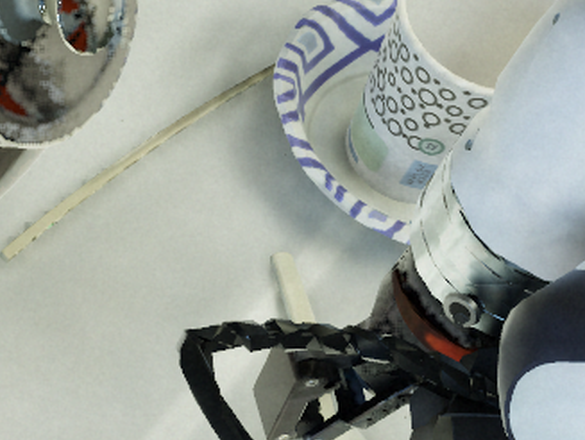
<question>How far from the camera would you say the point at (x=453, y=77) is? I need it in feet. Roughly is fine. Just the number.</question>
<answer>5</answer>
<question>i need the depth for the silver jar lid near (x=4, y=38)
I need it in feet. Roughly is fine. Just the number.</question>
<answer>5</answer>
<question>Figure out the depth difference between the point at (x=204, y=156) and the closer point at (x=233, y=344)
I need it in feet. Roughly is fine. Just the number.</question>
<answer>1</answer>
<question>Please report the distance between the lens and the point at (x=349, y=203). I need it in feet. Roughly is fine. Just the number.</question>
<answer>5</answer>
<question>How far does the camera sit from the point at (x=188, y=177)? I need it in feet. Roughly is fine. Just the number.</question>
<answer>5</answer>
